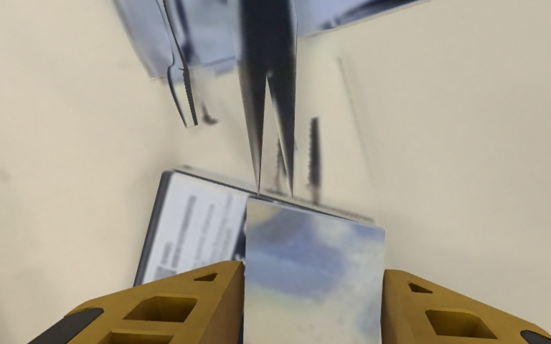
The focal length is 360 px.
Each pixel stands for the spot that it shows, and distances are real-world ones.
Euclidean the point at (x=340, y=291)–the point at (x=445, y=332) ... 0.028 m.
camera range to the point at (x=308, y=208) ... 0.116 m.
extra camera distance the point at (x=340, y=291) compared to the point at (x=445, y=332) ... 0.021 m.
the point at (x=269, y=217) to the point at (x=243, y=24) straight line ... 0.057 m.
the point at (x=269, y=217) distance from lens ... 0.095 m.
